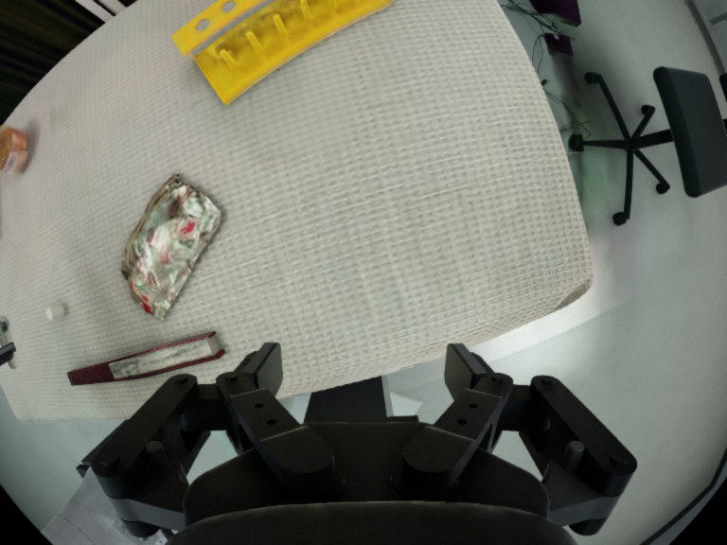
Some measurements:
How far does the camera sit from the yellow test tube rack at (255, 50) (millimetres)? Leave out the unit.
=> 285
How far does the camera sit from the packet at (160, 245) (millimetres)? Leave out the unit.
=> 298
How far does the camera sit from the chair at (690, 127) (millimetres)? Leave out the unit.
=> 536
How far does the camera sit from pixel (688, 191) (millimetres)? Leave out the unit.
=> 605
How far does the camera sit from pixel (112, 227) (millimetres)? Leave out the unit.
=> 319
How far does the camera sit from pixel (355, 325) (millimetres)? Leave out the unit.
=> 339
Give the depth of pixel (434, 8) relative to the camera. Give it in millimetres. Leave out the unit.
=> 284
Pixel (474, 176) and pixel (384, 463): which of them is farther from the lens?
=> pixel (474, 176)
